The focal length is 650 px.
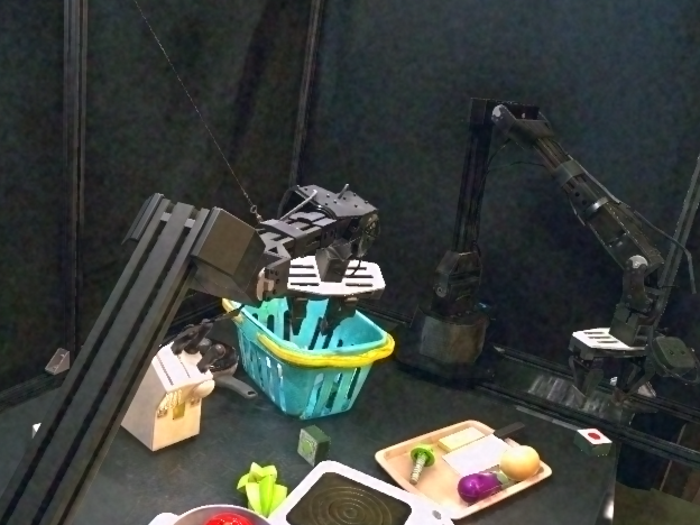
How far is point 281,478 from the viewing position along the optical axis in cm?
81.1

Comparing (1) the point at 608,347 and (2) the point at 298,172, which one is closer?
(1) the point at 608,347

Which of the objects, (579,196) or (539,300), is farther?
(539,300)

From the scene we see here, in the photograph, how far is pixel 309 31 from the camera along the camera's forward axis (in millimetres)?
1307

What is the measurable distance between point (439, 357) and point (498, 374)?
145 mm

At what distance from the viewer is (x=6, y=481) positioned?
2.374 feet

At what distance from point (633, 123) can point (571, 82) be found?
0.418ft

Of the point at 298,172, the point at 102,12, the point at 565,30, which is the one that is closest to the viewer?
the point at 102,12

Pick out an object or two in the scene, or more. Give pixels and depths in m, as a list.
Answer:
- teal basket (295,360): 0.858 m
- purple eggplant (498,482): 0.833 m
- toy cleaver (490,449): 0.928 m

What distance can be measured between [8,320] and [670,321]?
106.7cm

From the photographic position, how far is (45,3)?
2.554 feet

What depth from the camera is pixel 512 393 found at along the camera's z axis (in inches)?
43.29

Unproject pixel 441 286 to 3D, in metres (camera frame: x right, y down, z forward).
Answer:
(0.155, 0.041, 1.117)

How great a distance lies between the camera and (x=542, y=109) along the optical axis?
1206 millimetres

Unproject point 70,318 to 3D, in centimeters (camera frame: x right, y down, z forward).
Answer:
(-39.9, 7.9, 91.5)

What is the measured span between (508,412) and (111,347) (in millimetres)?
802

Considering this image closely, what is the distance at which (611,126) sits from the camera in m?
1.131

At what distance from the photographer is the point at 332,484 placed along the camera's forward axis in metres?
0.763
